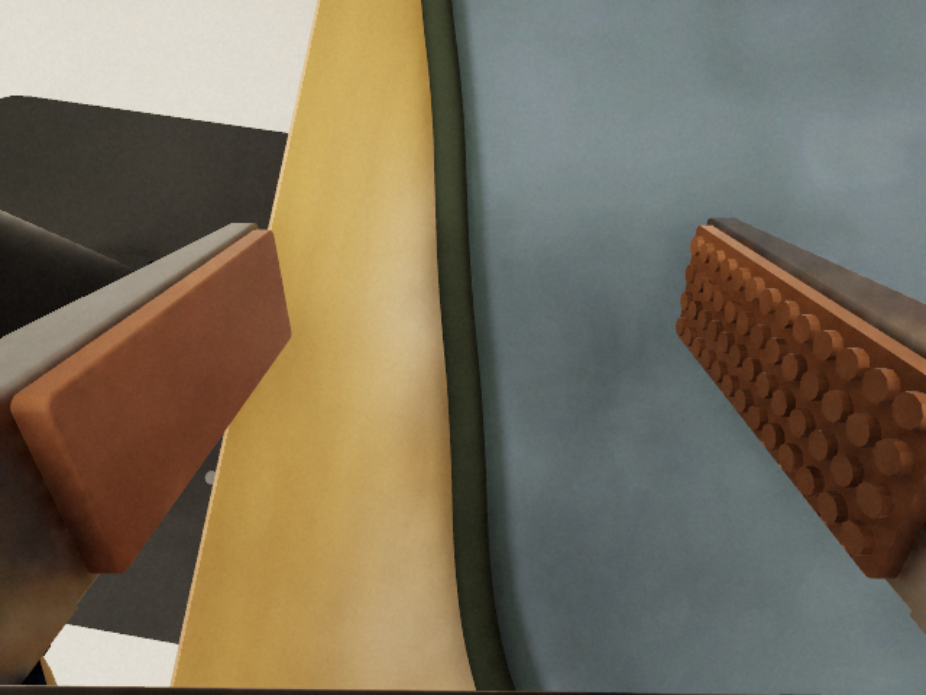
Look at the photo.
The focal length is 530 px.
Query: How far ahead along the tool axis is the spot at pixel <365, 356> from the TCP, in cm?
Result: approx. 1.4 centimetres
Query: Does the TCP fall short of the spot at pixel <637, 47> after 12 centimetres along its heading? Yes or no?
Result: no
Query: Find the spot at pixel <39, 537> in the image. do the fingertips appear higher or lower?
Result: higher
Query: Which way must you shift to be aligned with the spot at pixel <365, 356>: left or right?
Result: left
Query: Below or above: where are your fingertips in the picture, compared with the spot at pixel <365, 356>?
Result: above
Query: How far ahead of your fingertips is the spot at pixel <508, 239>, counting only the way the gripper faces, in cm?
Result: approx. 2.5 centimetres
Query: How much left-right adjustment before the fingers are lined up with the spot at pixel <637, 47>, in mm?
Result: 38 millimetres to the right
